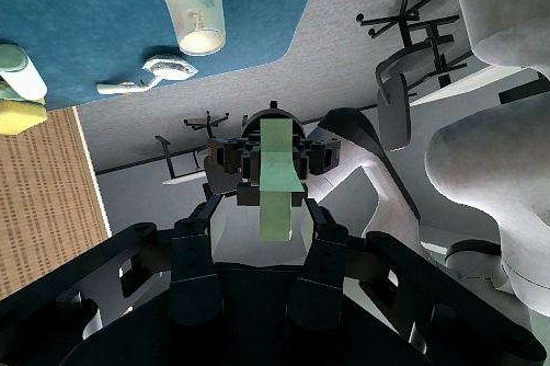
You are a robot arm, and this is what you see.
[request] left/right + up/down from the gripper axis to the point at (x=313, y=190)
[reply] right by 7.4 centimeters, down by 6.3 centimeters
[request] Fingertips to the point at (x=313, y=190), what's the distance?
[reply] 25.0 centimeters
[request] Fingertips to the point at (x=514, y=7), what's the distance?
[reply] 30.9 centimeters
